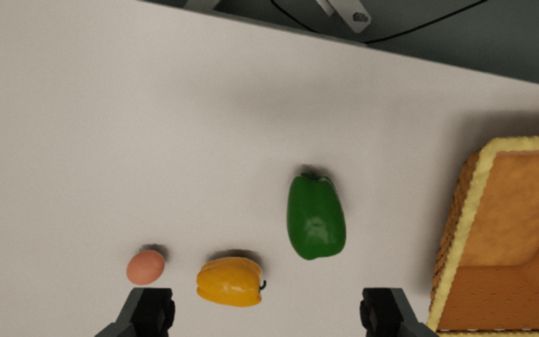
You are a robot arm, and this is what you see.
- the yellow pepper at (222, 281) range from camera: 45.9 cm
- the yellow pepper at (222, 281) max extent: 10.9 cm
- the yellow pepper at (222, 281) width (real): 7.0 cm
